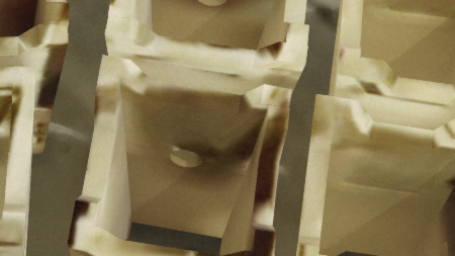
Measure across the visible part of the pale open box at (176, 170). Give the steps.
Real span ≈ 8.5 cm
Edges: (89, 155), (275, 189)
Apparent span = √((275 − 89)² + (189 − 155)²) = 189 px
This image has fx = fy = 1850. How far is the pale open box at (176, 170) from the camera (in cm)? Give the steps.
Depth = focal length × real span / apparent span = 1850 × 8.5 / 189 = 83.2 cm
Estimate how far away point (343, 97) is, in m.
0.870
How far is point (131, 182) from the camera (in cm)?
92.3
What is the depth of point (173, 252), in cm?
81.2
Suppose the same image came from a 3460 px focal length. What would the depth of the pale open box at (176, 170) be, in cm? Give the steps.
Depth = focal length × real span / apparent span = 3460 × 8.5 / 189 = 155.6 cm
